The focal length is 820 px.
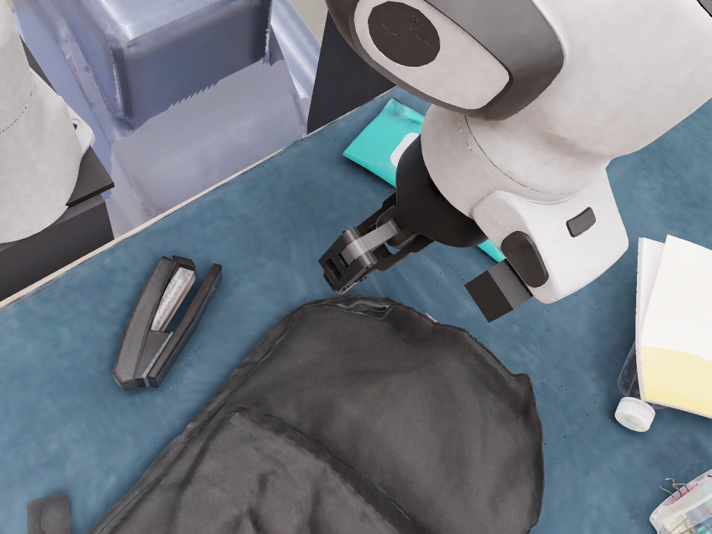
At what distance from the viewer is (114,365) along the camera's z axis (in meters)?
0.691

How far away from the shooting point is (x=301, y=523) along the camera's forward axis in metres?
0.654

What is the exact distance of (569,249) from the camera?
0.426 m

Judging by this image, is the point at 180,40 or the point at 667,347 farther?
the point at 180,40

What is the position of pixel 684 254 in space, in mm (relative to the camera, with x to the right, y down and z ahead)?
(294, -11, 737)

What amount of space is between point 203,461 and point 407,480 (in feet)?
0.536

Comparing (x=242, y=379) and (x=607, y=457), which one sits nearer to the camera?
(x=242, y=379)

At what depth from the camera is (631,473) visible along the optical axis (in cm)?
75.2

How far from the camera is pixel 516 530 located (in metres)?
0.637

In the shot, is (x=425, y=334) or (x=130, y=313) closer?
(x=425, y=334)

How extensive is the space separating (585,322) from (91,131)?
1.688 ft

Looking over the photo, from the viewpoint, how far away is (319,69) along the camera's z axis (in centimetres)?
110.2

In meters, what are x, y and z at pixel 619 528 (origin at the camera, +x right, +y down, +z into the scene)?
(0.234, 0.232, 0.729)

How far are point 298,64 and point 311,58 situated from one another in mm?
23

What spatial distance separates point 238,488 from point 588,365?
0.354 metres

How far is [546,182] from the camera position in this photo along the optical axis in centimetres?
40.0

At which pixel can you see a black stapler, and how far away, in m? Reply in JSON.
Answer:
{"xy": [140, 346], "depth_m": 0.699}

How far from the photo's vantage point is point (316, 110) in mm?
1174
